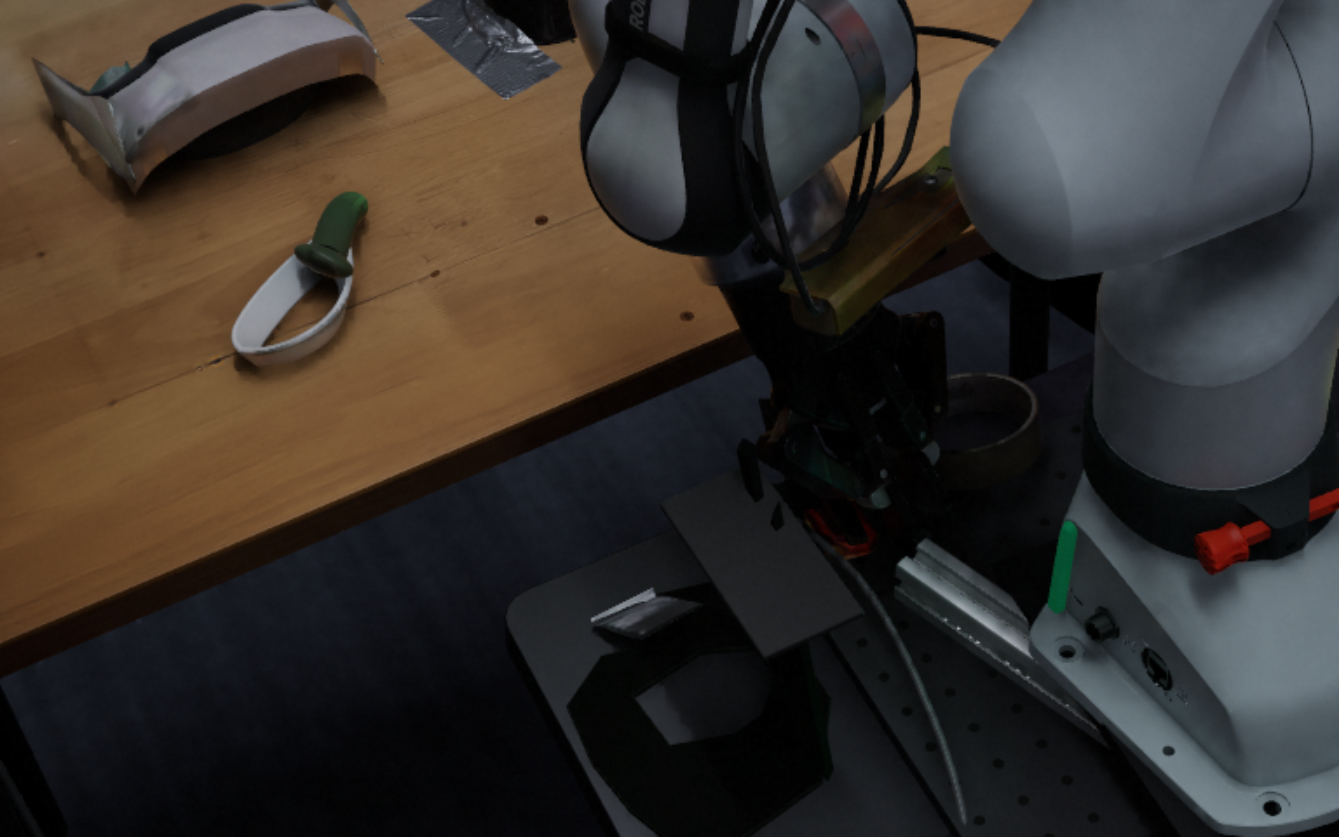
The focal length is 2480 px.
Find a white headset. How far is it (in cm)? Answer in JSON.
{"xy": [145, 121], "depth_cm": 156.1}
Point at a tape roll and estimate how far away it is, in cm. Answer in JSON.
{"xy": [1006, 462], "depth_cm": 137.3}
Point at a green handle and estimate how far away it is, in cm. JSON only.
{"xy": [332, 246], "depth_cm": 152.0}
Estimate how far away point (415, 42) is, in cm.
170.4
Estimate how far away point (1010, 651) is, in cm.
128.7
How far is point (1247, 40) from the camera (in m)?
0.958
